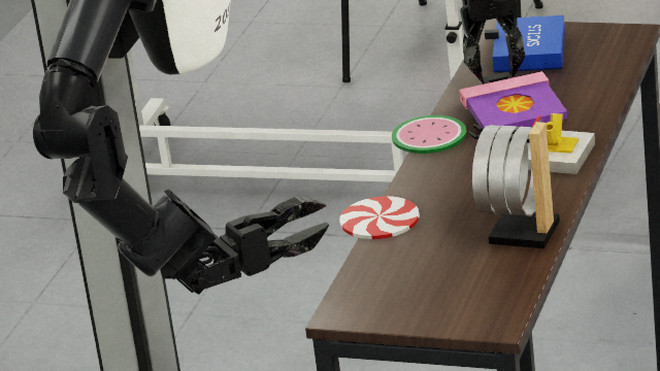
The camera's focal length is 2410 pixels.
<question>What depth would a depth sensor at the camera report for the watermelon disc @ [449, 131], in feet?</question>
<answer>13.9</answer>
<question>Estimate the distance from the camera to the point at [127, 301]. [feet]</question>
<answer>14.0</answer>
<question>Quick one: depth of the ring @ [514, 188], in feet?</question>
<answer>12.4</answer>
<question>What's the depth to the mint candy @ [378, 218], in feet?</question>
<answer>13.1</answer>
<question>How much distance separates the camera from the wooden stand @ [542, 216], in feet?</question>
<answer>12.6</answer>
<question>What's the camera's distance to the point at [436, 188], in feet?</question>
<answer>13.4</answer>
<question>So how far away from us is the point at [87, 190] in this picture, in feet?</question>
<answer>11.9</answer>
